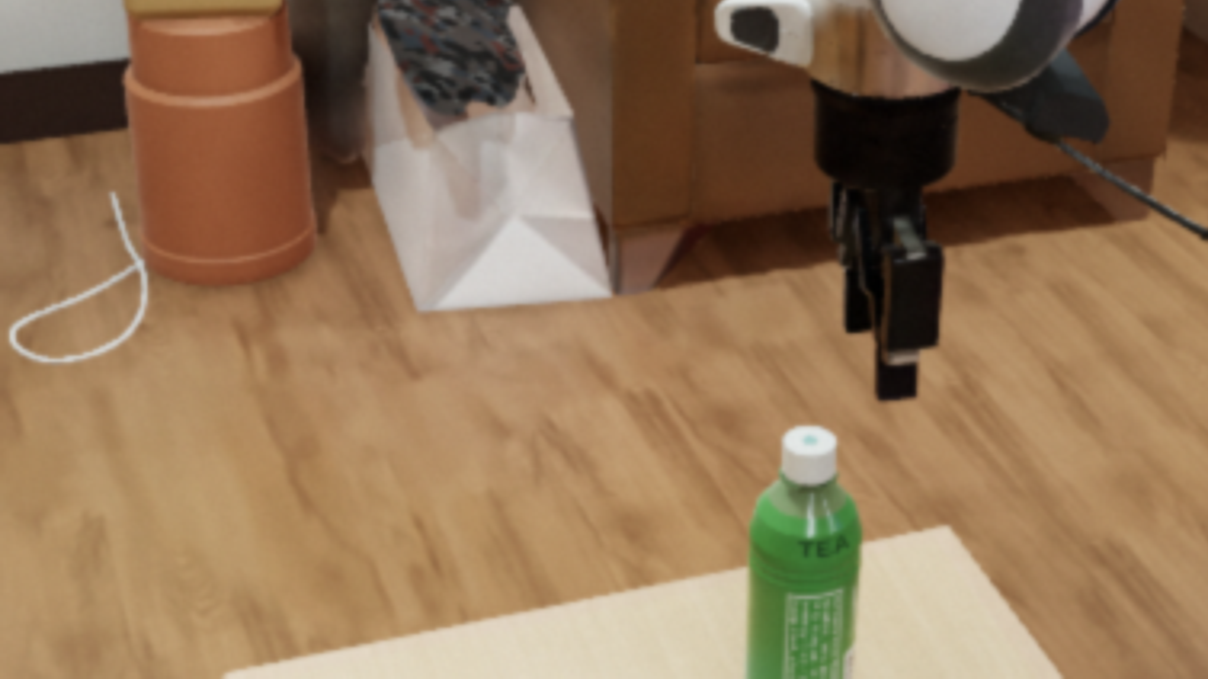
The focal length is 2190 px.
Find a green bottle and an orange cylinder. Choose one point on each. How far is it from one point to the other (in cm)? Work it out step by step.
Green bottle: pixel (796, 533), depth ≈ 122.1 cm
Orange cylinder: pixel (225, 136), depth ≈ 258.0 cm
Gap across the image ≈ 74.0 cm
Depth gap = 258.0 - 122.1 = 135.9 cm
Distance = √(gap across the image² + depth gap²) = √(74.0² + 135.9²) = 154.7 cm
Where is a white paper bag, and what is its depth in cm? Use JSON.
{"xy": [469, 222], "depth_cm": 260.8}
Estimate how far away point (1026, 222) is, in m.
2.908
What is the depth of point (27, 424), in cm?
238.2
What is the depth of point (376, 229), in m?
2.816
